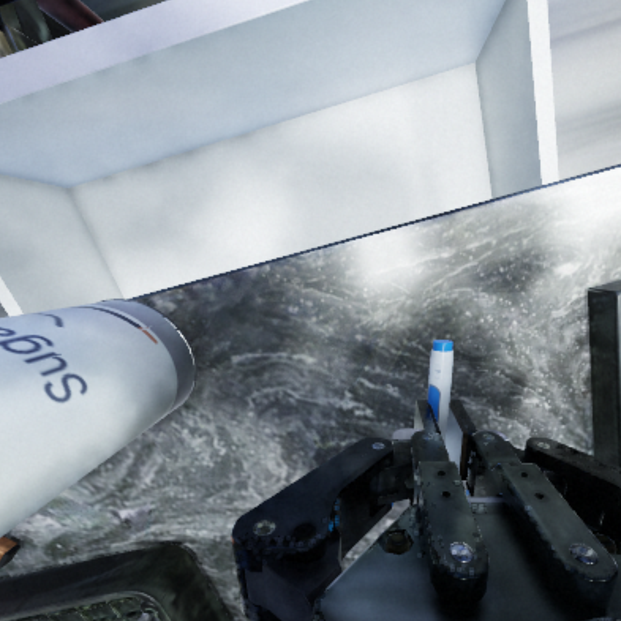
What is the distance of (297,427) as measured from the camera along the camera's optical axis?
0.751ft

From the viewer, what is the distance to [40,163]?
0.378m

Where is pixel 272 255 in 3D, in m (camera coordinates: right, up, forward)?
(-0.029, 0.049, 0.409)

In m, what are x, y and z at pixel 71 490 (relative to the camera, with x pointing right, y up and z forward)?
(-0.170, -0.142, 0.274)

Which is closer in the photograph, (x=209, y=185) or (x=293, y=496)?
(x=293, y=496)

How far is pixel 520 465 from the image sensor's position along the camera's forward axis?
0.256 ft

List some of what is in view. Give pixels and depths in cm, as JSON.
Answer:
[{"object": "marker", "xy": [443, 356], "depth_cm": 13.7}]

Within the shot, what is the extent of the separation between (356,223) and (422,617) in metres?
0.366

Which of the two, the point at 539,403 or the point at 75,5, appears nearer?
the point at 539,403

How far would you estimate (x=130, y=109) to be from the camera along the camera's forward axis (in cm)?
31.9

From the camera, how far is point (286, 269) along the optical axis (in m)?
0.216

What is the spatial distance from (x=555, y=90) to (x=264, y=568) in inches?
46.57

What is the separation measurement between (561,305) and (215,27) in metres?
0.259

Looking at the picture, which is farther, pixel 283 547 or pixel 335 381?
pixel 335 381

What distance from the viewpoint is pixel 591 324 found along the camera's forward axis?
173mm

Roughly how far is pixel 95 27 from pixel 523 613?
0.338m

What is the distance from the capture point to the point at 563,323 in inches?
7.15

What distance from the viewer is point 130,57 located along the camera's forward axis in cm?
26.4
